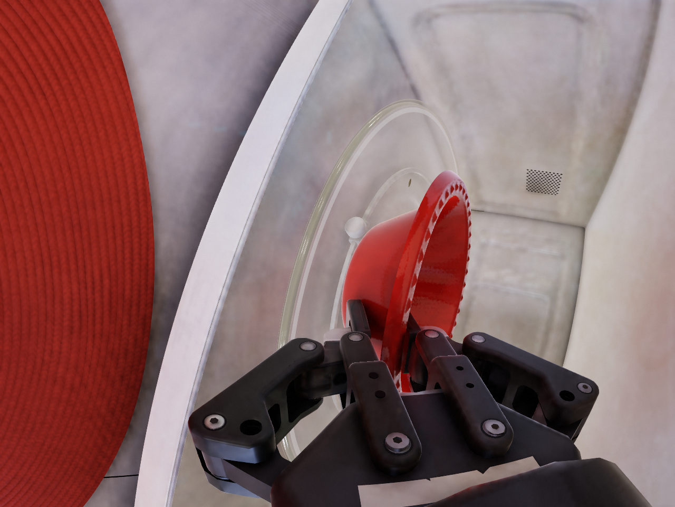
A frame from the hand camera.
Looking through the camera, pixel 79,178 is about 0.12 m away.
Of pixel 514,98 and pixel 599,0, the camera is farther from pixel 514,98.
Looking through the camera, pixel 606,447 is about 0.14 m away.
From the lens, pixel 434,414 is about 0.08 m away.
